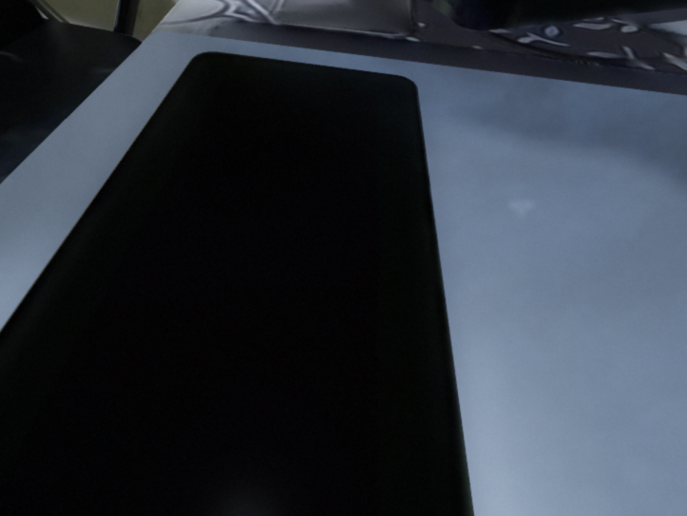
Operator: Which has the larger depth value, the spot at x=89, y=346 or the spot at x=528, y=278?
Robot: The spot at x=528, y=278
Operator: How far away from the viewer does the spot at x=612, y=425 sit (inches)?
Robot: Around 2.5 inches
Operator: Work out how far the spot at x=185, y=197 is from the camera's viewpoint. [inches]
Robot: Around 3.0 inches
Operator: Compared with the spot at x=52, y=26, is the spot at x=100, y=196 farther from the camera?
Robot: No
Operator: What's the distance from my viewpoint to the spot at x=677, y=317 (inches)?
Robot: Around 3.1 inches
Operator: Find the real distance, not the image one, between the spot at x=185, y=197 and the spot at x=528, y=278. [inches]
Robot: Around 3.0 inches
